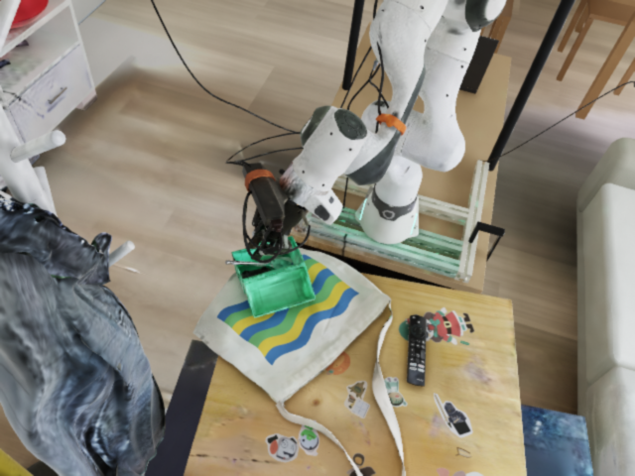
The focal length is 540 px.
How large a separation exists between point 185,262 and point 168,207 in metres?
0.330

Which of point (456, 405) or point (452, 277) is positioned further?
point (452, 277)

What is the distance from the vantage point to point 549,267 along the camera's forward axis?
2.511 meters

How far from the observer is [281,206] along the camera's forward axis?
3.119 feet

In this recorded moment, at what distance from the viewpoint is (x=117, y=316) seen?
0.885m

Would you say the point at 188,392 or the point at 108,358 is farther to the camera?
the point at 188,392

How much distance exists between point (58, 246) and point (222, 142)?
7.174 ft

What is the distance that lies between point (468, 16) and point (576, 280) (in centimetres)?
180.3

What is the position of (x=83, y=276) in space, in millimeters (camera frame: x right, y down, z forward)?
(-345, 56, 796)

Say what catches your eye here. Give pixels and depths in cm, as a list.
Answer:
- black remote control [415, 378]: 105.7 cm
- striped tote bag [239, 336]: 108.6 cm
- white furniture [41, 108]: 253.9 cm

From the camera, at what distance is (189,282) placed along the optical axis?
227.8 centimetres

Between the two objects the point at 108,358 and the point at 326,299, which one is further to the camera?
the point at 326,299

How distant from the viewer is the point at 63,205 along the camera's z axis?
247.1 centimetres

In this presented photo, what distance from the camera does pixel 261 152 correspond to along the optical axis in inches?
110.74

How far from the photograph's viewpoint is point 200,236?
2434 mm

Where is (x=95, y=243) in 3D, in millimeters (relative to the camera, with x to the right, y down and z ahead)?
(-338, 8, 823)

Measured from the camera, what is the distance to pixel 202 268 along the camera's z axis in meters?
2.328

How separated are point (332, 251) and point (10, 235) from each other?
0.980 metres
